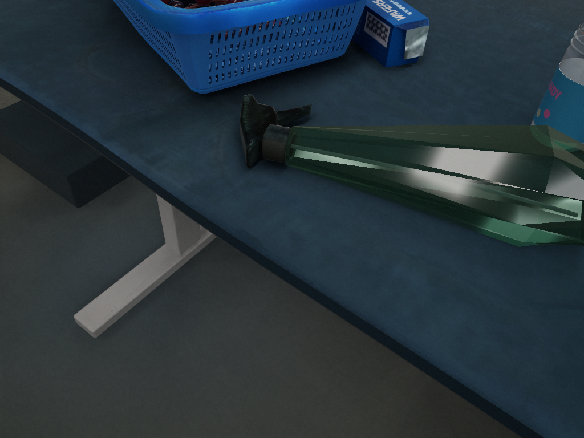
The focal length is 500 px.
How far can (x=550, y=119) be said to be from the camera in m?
0.464

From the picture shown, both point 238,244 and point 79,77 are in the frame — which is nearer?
point 238,244

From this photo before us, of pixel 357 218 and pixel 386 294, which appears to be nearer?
pixel 386 294

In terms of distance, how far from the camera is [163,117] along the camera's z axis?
48.1cm

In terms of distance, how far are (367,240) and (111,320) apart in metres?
0.904

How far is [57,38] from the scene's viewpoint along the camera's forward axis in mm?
578

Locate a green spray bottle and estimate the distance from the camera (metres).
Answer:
[470,181], 0.361 metres

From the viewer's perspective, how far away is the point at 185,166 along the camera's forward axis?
432mm

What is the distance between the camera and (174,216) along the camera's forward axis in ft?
3.786

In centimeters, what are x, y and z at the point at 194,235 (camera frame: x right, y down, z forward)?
(-24.9, 4.3, 126.4)

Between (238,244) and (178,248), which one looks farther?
(178,248)

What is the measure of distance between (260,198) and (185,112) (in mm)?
144

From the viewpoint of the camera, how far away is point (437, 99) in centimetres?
53.2

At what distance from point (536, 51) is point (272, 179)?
1.377 ft

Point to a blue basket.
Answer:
[182, 36]

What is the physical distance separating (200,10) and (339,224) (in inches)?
8.39

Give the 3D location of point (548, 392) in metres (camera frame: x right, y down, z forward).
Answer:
(0.157, 0.106, 0.305)

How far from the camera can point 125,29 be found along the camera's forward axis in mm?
603

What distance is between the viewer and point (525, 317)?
34.2 cm
